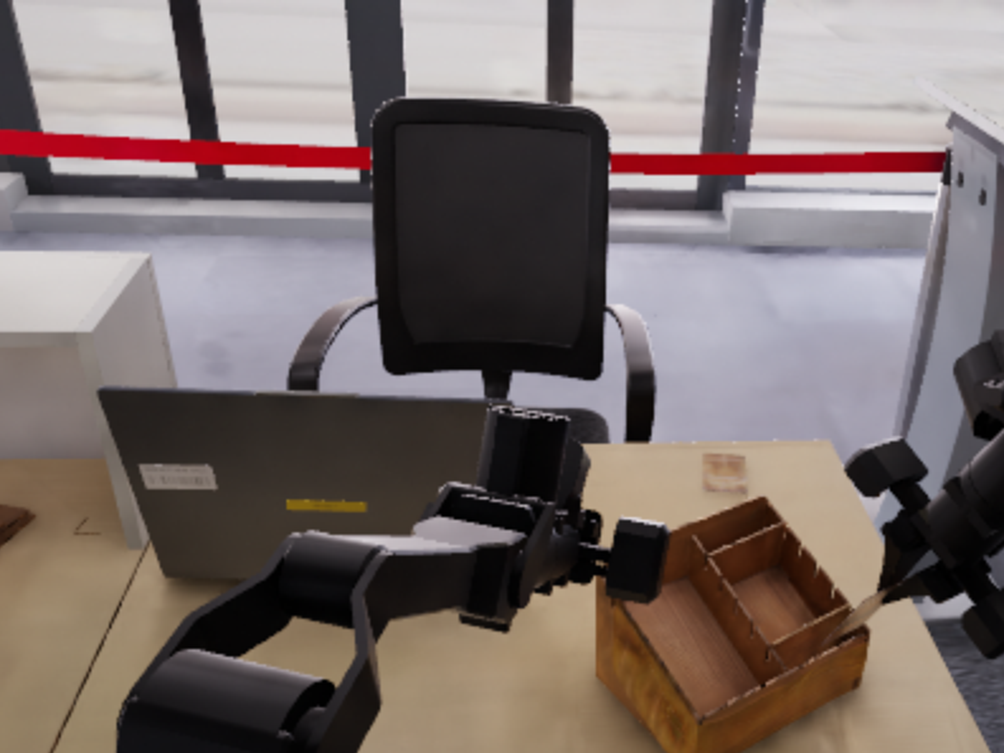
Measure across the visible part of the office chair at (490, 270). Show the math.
Physical size ≈ 50.4 cm
Opposite edges: (475, 370), (517, 101)
Apparent size = √((517 - 475)² + (370 - 101)²) = 272 px
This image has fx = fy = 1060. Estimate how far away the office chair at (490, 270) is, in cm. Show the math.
Distance = focal length × physical size / apparent size = 1060 × 50.4 / 272 = 196.4 cm
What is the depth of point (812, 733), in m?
0.948
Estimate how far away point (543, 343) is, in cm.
202.9
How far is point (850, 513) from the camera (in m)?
1.252
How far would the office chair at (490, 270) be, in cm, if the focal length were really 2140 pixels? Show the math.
Distance = focal length × physical size / apparent size = 2140 × 50.4 / 272 = 396.5 cm
